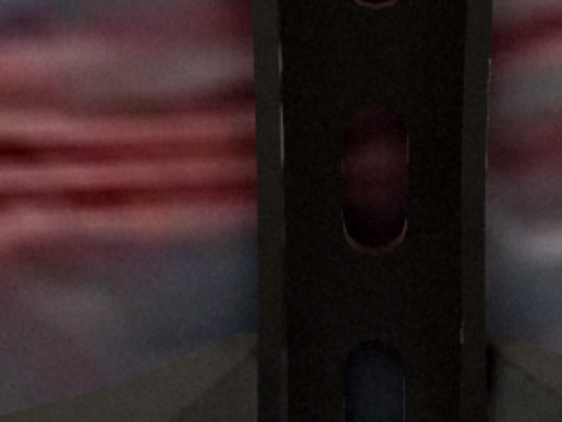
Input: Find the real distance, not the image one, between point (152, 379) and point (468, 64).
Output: ~1.2 in
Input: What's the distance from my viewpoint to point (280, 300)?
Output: ~3.9 in
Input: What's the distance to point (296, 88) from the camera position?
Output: ~4.3 in
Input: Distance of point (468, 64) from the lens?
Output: ~3.6 in
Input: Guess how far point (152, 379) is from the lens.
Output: ~3.4 in
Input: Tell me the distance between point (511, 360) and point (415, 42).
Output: ~1.1 in
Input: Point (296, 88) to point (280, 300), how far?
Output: ~0.8 in
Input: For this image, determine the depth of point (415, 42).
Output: ~4.2 in
